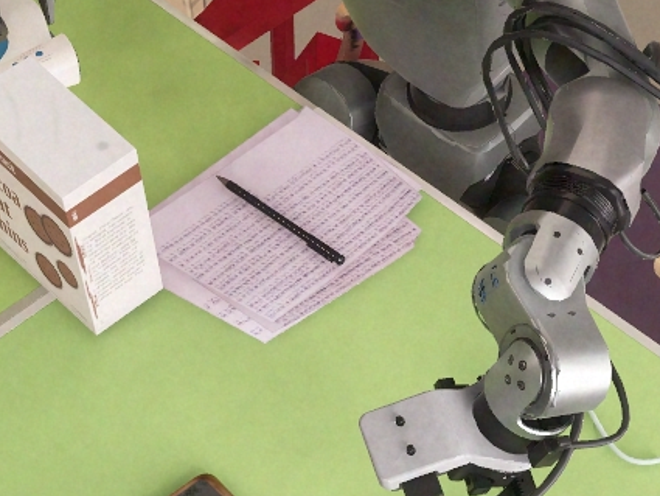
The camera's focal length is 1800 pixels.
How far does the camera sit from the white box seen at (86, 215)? 1.33 m.
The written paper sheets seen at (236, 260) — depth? 1.48 m.
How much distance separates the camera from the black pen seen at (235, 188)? 1.53 m.
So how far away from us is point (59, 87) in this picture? 1.37 m.
